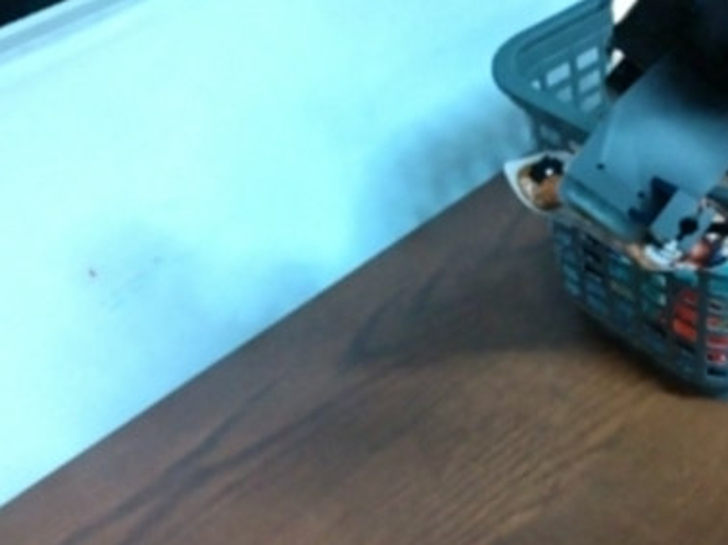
Measured from the camera, is the blue grey plastic basket at column 719, row 384 farther than the surface at column 392, row 27? Yes or no?
No.

What's the range from the camera to the surface at column 260, row 421?
87.5 cm.

Compute the depth of the surface at column 350, row 100 in camera coordinates.
90.4 cm.

Which sits further from the lens, the surface at column 262, row 350 or the surface at column 533, row 41?
The surface at column 262, row 350.

What is the distance between the camera and the surface at column 425, row 41?
93.1 cm.

How far back from the lens is the surface at column 302, row 152?
89.6 cm.

Straight-line distance, the surface at column 392, row 27 to the blue grey plastic basket at column 719, row 384?
45.4 cm.

